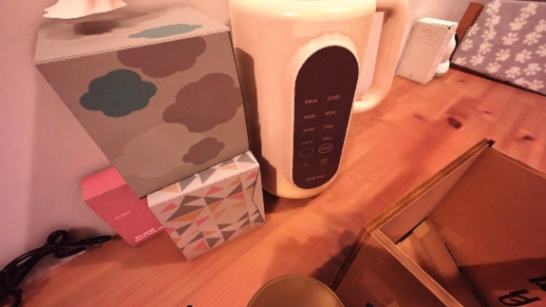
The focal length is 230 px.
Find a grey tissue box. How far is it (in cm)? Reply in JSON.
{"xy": [176, 126], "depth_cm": 19.0}
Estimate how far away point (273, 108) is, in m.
0.237
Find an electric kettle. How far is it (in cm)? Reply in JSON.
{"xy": [273, 24], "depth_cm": 18.3}
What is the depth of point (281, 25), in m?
0.181
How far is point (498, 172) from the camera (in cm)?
18.7
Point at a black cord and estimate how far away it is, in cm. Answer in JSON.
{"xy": [9, 290], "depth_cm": 23.6}
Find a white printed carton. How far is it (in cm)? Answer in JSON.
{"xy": [422, 56], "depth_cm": 61.7}
